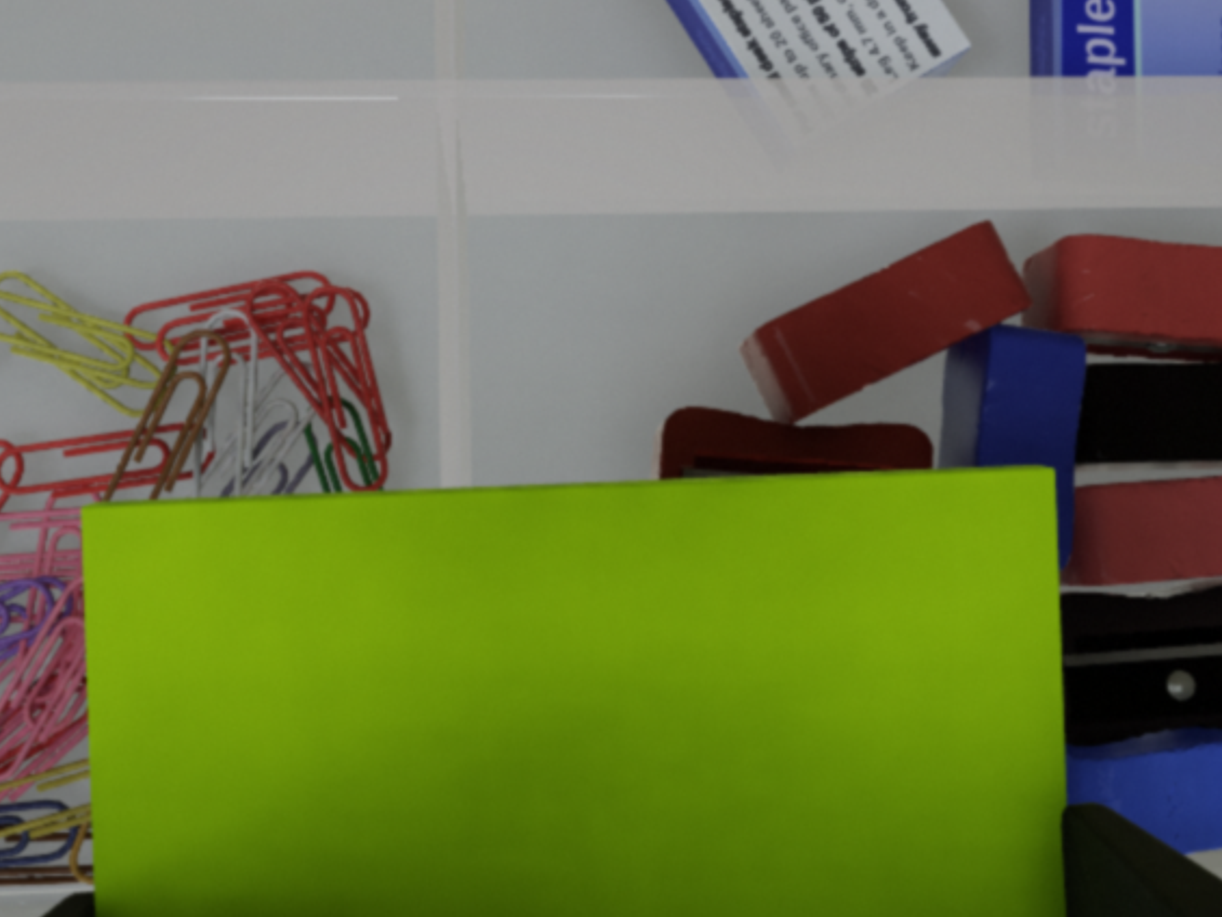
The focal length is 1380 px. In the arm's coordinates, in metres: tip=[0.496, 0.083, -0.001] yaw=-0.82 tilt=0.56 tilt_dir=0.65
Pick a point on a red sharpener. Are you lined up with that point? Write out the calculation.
Red sharpener: at (987, 280)
Where the gripper would land: (556, 779)
Gap right in the image ≈ 0.057 m
Gap up in the image ≈ 0.061 m
Image right, in the arm's axes = (cos(yaw), sin(yaw)) = (cos(-0.82), sin(-0.82)) = (0.682, -0.731)
Image up, in the arm's axes = (-sin(yaw), cos(yaw)) = (0.731, 0.682)
Move = gap right × image right + gap up × image up = 0.057 × (0.682, -0.731) + 0.061 × (0.731, 0.682) = (0.083, 0.000) m
New position = tip + move = (0.496, 0.083) + (0.083, 0.000) = (0.579, 0.083) m
Length of the move = √(0.083² + 0.000²) = 0.083 m
Lined up (within 0.02 m)? 0.083 ≥ 0.02, so no
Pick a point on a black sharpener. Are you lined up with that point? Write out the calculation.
Black sharpener: at (1212, 652)
Where the gripper would land: (556, 779)
Gap right in the image ≈ 0.084 m
Gap up in the image ≈ 0.012 m
Image right, in the arm's axes = (cos(yaw), sin(yaw)) = (cos(-0.82), sin(-0.82)) = (0.682, -0.731)
Image up, in the arm's axes = (-sin(yaw), cos(yaw)) = (0.731, 0.682)
Move = gap right × image right + gap up × image up = 0.084 × (0.682, -0.731) + 0.012 × (0.731, 0.682) = (0.066, -0.053) m
New position = tip + move = (0.496, 0.083) + (0.066, -0.053) = (0.562, 0.030) m
Length of the move = √(0.066² + (-0.053)²) = 0.085 m
Lined up (within 0.02 m)? 0.085 ≥ 0.02, so no
